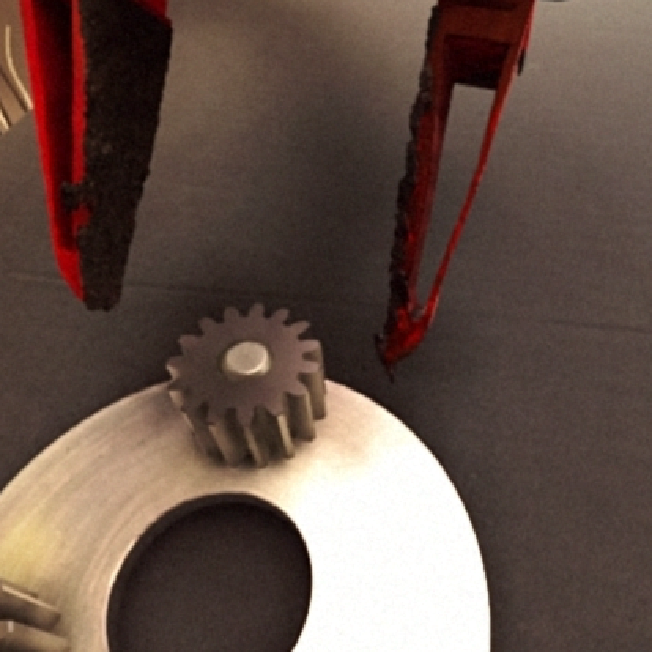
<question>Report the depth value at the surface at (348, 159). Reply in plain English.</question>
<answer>26.5 centimeters, roughly.</answer>
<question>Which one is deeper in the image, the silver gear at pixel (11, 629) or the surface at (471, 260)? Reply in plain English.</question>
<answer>The surface at (471, 260) is the more distant one.</answer>
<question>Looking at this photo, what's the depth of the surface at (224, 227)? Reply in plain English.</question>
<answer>I'd estimate 23.3 centimeters.</answer>
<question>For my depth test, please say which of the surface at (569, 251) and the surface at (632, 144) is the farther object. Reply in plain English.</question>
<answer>The surface at (632, 144), by depth.</answer>
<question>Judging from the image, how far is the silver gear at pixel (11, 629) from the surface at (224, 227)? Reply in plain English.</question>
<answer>About 17.0 centimeters, straight-line.</answer>
